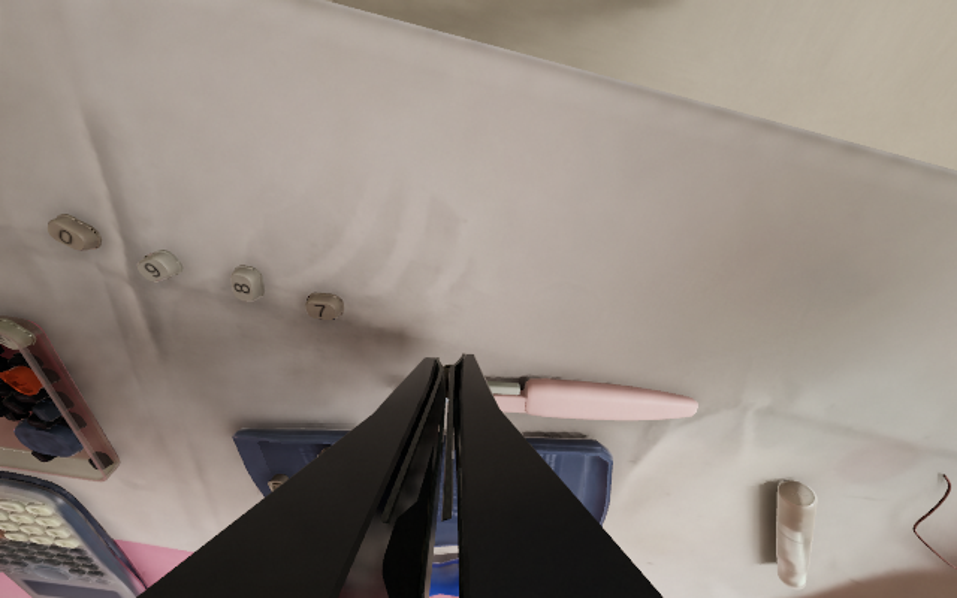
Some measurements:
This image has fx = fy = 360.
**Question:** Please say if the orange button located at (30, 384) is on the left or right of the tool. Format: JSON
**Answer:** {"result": "left"}

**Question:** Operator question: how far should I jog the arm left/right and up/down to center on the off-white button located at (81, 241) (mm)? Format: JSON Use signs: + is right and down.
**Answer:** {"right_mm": -108, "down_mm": -34}

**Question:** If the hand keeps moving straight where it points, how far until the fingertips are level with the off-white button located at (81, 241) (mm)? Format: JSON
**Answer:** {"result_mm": 21}

